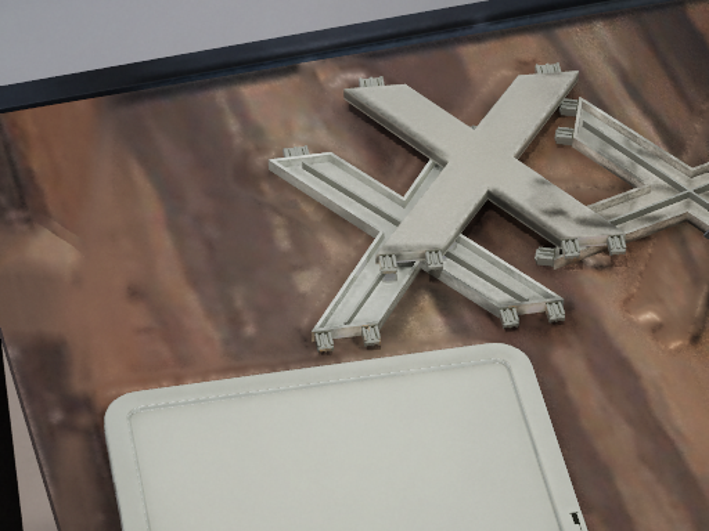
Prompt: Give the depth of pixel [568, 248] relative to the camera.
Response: 1.61 m

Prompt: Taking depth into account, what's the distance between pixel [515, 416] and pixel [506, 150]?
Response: 0.21 m

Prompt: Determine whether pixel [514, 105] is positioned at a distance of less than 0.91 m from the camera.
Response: nope

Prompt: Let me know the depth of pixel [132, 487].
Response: 1.48 m

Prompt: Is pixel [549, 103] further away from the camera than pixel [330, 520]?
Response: yep

